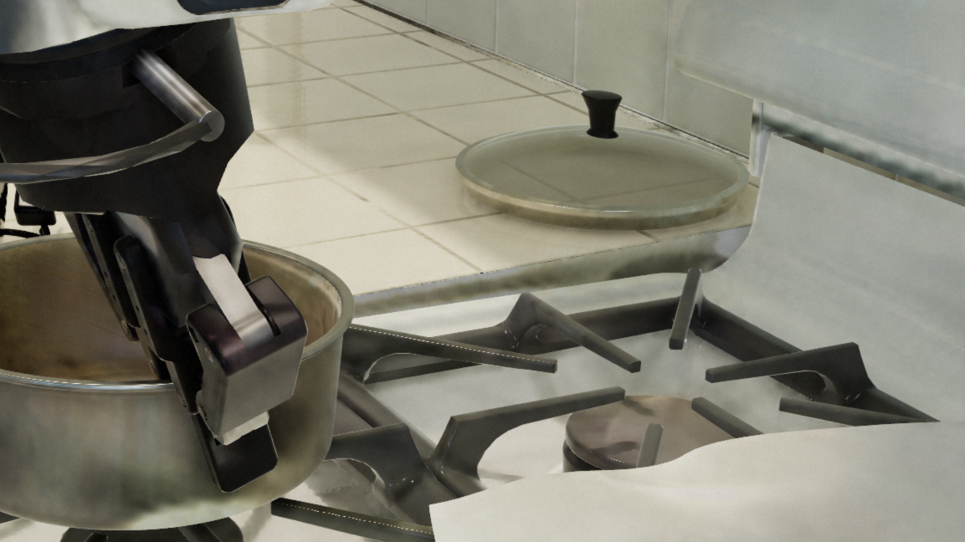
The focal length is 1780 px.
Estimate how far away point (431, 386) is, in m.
0.834
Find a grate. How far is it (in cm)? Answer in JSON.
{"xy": [844, 364], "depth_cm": 79.8}
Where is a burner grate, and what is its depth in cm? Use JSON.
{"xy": [356, 450], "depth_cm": 68.9}
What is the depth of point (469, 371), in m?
0.844
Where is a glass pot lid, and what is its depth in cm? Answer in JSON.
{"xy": [696, 176], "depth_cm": 100.4}
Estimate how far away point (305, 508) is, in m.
0.631
